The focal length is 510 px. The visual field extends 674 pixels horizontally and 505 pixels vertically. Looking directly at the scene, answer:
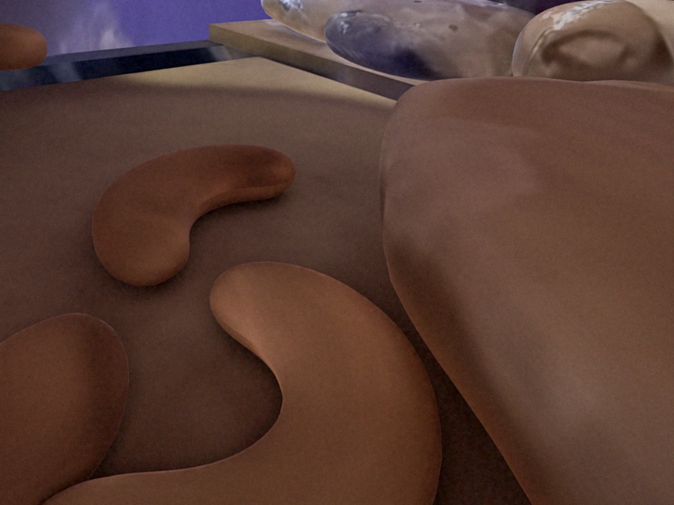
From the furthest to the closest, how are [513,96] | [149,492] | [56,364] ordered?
[513,96], [56,364], [149,492]

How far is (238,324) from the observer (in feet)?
0.415

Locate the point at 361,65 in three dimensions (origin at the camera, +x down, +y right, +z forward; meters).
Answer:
(-0.139, 0.018, 0.376)

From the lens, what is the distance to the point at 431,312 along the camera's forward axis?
96 mm

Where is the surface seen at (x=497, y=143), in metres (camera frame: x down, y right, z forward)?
(-0.024, 0.036, 0.112)

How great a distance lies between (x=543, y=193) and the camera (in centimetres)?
9.3

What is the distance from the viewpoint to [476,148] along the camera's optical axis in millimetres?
110

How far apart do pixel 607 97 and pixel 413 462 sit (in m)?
0.125

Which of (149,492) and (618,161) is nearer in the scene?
(149,492)

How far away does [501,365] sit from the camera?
0.078 meters

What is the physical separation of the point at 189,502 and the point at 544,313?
62mm

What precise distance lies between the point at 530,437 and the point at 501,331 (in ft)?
0.050

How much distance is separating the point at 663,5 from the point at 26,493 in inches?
14.70

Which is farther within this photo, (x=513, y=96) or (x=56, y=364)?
(x=513, y=96)

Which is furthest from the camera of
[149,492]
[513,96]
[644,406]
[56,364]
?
[513,96]

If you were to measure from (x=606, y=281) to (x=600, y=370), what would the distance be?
0.62 inches

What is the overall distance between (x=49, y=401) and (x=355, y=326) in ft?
0.210

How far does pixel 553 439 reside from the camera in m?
0.067

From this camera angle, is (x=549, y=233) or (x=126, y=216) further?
(x=126, y=216)

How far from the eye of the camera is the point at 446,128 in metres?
0.122

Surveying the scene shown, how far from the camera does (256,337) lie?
0.404 feet

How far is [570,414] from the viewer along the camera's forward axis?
0.209 ft

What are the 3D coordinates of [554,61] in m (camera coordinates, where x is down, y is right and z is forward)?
(-0.119, 0.135, 0.313)
